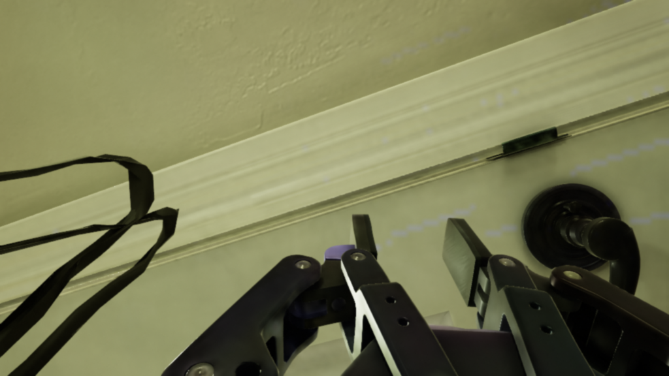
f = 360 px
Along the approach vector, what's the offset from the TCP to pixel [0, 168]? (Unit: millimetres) 166 millimetres along the approach axis.
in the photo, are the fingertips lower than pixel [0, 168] Yes.
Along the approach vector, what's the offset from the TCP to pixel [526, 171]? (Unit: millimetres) 107 millimetres along the approach axis.
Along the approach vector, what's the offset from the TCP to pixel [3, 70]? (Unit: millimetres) 191 millimetres along the approach axis.
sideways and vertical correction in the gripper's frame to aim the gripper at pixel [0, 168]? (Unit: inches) To center pixel [0, 168] on the tool axis, the gripper moves 13.4 inches to the left and 0.6 inches down.
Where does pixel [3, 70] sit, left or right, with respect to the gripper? Left for pixel [3, 70].
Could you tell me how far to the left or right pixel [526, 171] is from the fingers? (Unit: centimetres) 10.8 centimetres to the right, roughly.
